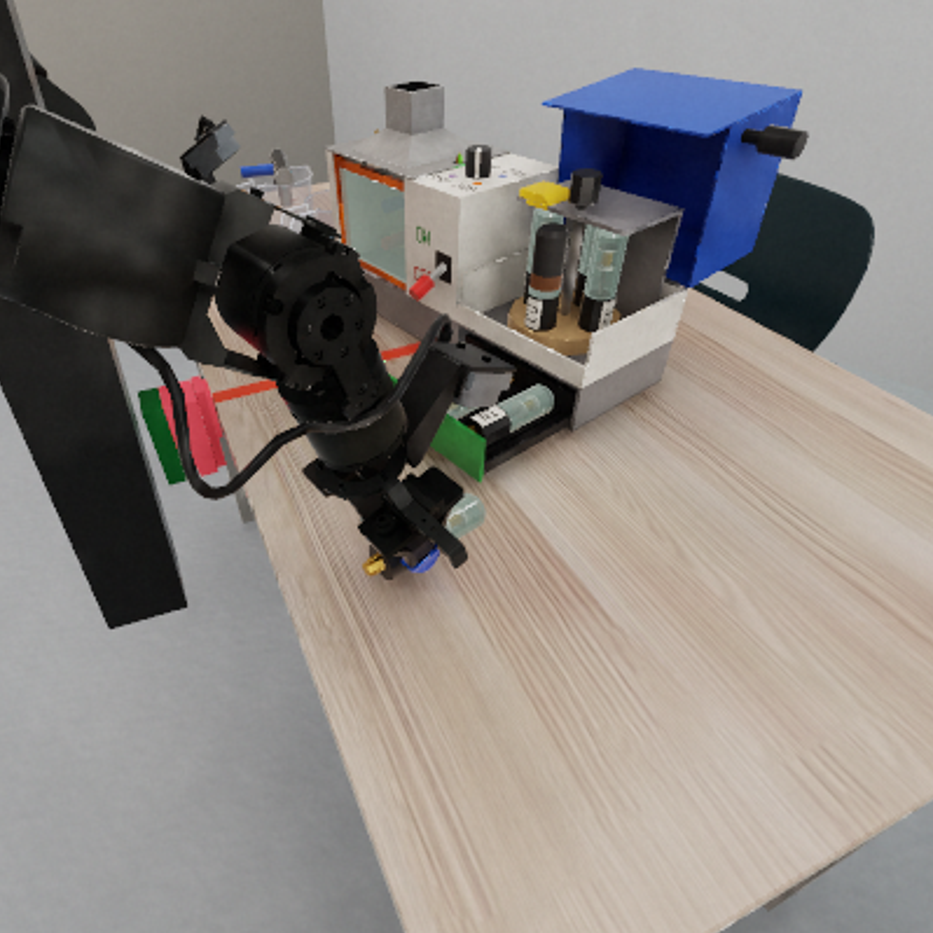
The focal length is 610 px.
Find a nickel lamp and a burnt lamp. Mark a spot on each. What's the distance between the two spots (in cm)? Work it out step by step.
Nickel lamp: at (515, 412), depth ≈ 53.9 cm
Burnt lamp: at (546, 239), depth ≈ 51.8 cm
Offset across the image ≈ 14.5 cm
Depth offset = 53.9 - 51.8 = 2.1 cm
Straight-line distance = sqrt(offset across the image^2 + depth offset^2) = sqrt(14.5^2 + 2.1^2) = 14.7 cm
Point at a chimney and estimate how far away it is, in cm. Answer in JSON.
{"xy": [415, 134], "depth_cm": 63.2}
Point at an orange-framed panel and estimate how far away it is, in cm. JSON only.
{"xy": [382, 206], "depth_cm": 65.8}
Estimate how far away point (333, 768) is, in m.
1.083
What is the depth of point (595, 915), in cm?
29.4
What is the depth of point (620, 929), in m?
0.290
